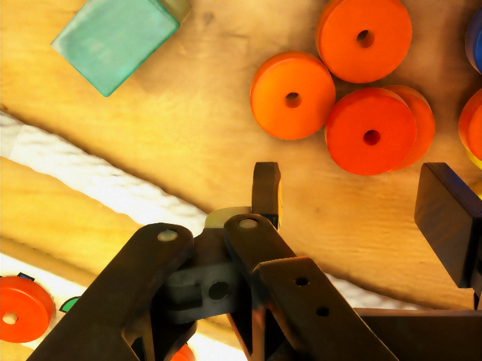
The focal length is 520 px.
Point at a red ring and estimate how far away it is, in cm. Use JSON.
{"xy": [386, 152], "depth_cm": 21.8}
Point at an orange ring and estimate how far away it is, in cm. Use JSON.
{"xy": [295, 64], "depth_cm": 21.2}
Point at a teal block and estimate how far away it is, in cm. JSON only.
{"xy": [97, 47], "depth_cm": 18.4}
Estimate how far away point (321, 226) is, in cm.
25.9
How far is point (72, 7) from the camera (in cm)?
21.4
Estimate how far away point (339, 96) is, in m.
0.23
